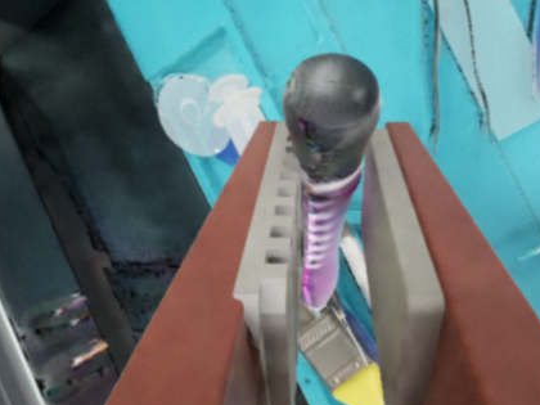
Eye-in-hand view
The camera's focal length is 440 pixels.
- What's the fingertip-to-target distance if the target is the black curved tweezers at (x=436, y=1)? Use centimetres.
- 12.7 centimetres
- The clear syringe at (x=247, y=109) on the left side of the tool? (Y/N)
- Y
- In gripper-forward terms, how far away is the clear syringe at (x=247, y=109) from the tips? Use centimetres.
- 12.3 centimetres
